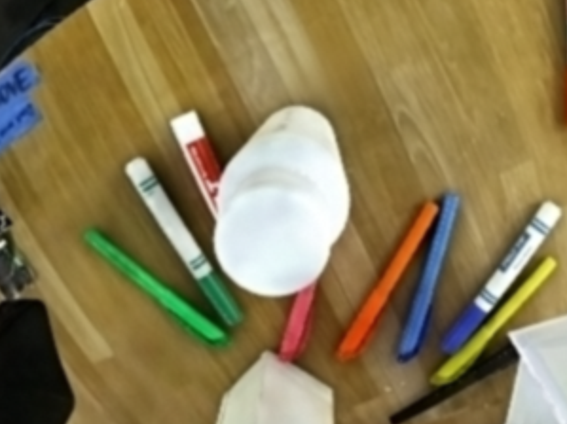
Relative to the gripper, the red marker at column 200, row 165 is on the left.
The planar move that aligns the end effector with the white bottle at column 291, row 146 is 1 centimetre left and 1 centimetre up.
Judging by the wrist camera, the tool tip reaches alignment with pixel column 196, row 59 by moving up.
The white marker at column 186, row 252 is positioned to the gripper's left.
To line up with pixel column 196, row 59, the gripper must shift left.
